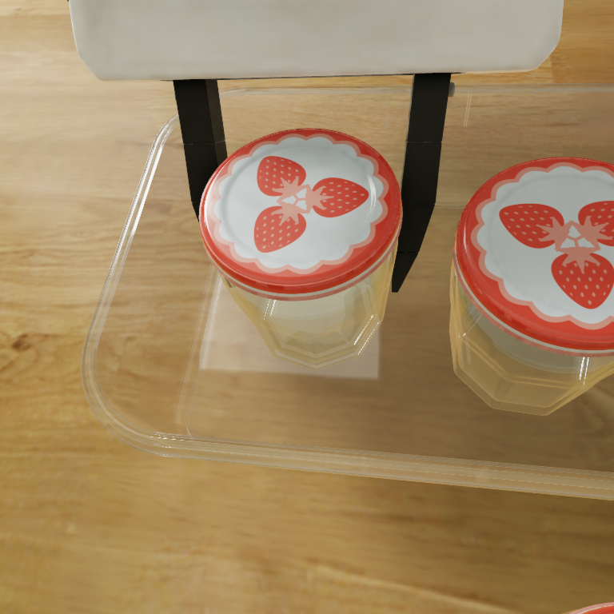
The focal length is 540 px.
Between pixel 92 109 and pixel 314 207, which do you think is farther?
pixel 92 109

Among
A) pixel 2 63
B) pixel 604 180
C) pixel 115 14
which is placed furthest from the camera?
pixel 2 63

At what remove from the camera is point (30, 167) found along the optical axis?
1.255 feet

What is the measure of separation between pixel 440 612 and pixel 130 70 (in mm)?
264

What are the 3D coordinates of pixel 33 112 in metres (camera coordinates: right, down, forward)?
(-0.208, -0.148, 0.412)

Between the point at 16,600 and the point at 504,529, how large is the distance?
0.221 m

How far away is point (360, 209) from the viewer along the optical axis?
21.0cm

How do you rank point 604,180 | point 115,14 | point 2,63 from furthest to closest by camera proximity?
point 2,63, point 115,14, point 604,180

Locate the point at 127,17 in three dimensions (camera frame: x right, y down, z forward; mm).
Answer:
(-75, -121, 227)

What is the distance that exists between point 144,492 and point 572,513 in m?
0.197

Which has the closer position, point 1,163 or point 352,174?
point 352,174

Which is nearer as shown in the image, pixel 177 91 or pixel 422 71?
pixel 422 71

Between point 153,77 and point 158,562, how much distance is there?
0.709 feet

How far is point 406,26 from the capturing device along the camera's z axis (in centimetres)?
21.4

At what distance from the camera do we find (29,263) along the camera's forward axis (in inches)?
13.38

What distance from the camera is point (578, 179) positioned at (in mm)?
205

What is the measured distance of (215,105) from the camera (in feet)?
0.830

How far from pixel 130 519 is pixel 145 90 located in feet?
1.009

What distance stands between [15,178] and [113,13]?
0.648 feet

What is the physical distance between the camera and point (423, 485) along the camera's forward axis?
0.822ft

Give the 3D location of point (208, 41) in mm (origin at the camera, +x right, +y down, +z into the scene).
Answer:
(-41, -110, 226)

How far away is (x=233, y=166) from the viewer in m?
0.227

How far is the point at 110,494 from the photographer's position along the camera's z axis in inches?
10.38
